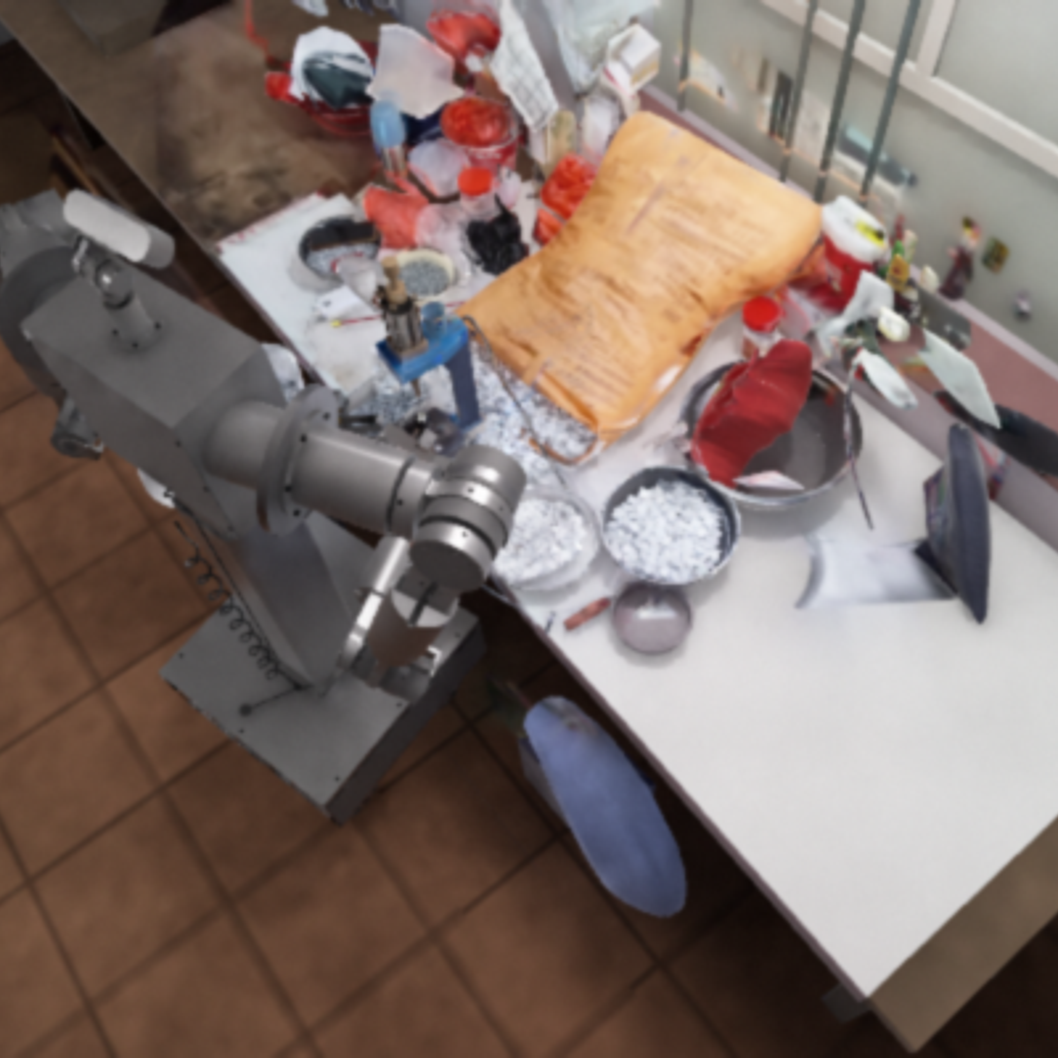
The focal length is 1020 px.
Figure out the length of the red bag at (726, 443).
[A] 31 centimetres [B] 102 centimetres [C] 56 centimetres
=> A
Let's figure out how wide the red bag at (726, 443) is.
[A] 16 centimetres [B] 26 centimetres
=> A
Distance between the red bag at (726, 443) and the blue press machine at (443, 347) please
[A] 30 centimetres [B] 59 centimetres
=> B
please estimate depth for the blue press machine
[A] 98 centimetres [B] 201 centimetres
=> B
